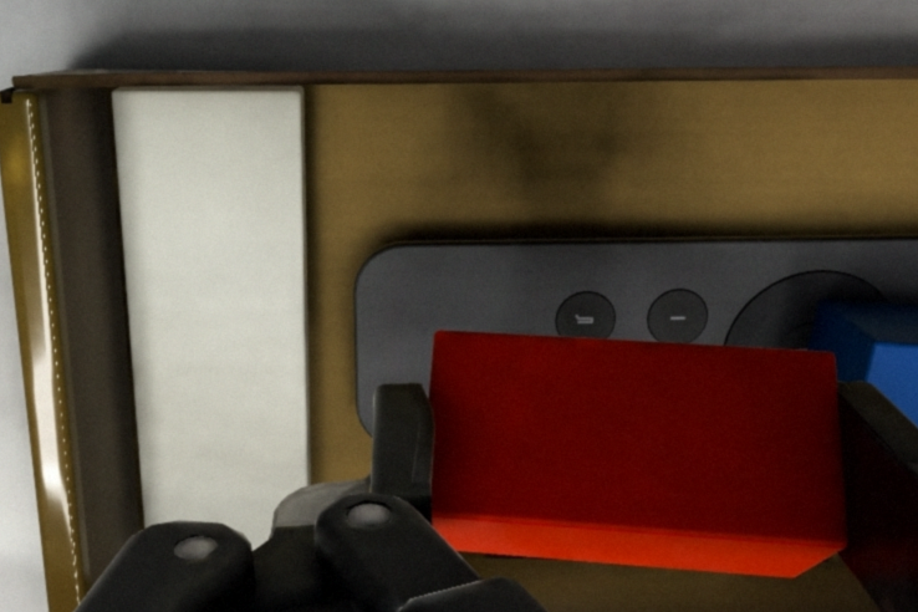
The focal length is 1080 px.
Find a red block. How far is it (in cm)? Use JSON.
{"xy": [729, 448], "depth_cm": 15.3}
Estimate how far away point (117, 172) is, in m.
0.222
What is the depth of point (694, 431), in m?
0.155
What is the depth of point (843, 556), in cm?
15.2
